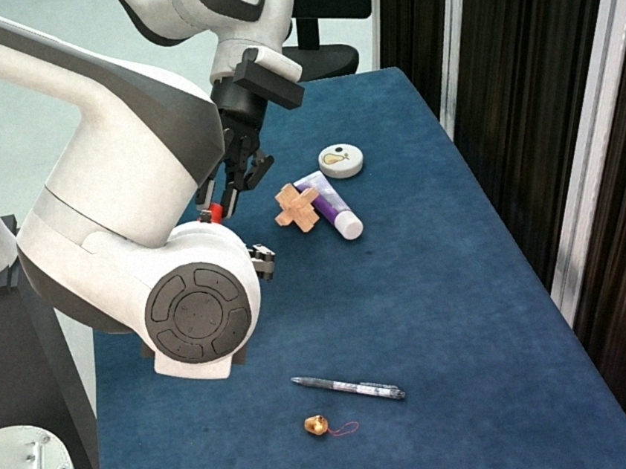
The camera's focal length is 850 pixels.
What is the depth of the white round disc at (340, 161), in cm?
138.4
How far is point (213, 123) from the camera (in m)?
0.59
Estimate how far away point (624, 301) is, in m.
1.32
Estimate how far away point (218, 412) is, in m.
1.04
